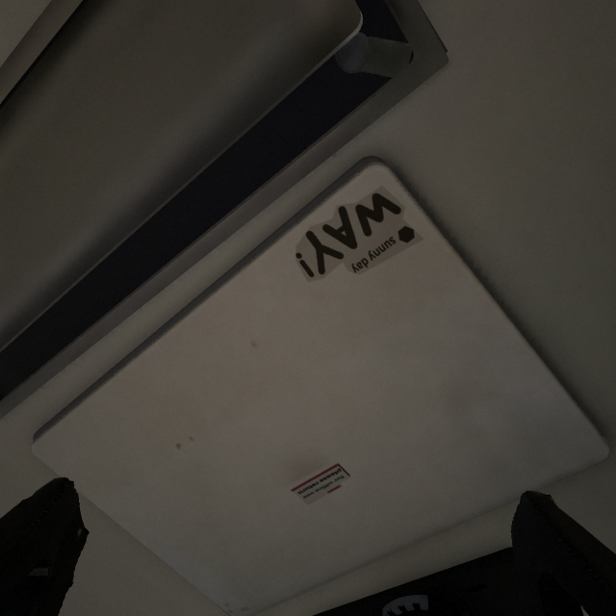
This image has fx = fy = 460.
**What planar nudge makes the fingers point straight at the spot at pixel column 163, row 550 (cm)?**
11.2 centimetres to the left / 25.9 centimetres down.

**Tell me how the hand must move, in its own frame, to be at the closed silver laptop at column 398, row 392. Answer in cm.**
5.5 centimetres to the right / 9.2 centimetres down / 14.7 centimetres forward.

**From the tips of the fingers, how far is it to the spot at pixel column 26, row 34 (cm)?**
About 26.1 centimetres.

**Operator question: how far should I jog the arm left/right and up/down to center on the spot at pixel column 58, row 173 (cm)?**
12.5 centimetres to the left / 2.9 centimetres up.

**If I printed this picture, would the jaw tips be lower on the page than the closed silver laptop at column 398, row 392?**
Yes.

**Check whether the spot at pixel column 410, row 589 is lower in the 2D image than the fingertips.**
Yes.

